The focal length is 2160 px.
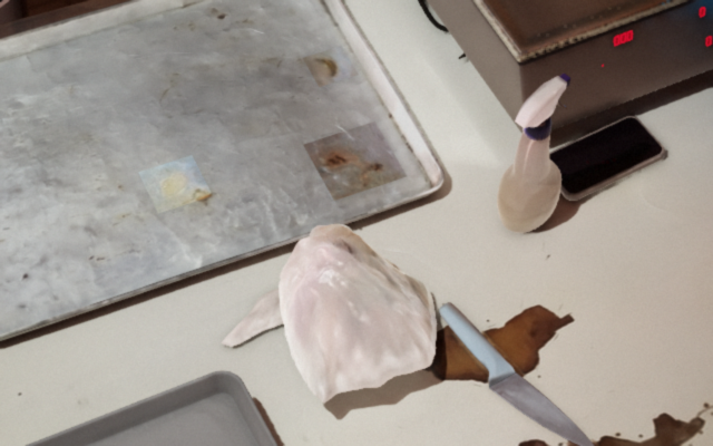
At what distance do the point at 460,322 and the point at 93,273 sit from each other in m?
0.449

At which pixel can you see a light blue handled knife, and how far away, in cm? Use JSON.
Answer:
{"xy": [496, 362], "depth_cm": 252.5}

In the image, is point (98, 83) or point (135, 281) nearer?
point (135, 281)

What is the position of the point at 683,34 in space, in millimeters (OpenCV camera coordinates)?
(413, -238, 2726)

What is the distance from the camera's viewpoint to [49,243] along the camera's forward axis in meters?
2.639

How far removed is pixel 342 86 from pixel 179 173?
0.828ft

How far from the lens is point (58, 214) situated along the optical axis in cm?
266.8

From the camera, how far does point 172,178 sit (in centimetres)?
270.5

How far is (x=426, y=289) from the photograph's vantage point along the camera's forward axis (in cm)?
257.6

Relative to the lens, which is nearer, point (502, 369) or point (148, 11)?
point (502, 369)

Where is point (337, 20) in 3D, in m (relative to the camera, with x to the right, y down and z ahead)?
(-0.026, -0.269, 2.875)

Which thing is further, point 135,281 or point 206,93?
point 206,93

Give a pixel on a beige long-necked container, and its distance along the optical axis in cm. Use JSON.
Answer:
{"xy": [537, 192], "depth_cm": 261.1}

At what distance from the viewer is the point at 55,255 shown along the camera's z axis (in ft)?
8.621

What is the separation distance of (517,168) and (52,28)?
668 mm

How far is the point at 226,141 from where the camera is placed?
9.006 feet

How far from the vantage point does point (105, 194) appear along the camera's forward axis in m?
2.688

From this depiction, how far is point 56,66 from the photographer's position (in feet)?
9.255

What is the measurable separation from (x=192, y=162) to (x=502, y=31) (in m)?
0.424

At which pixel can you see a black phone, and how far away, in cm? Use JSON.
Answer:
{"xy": [624, 153], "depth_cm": 272.8}
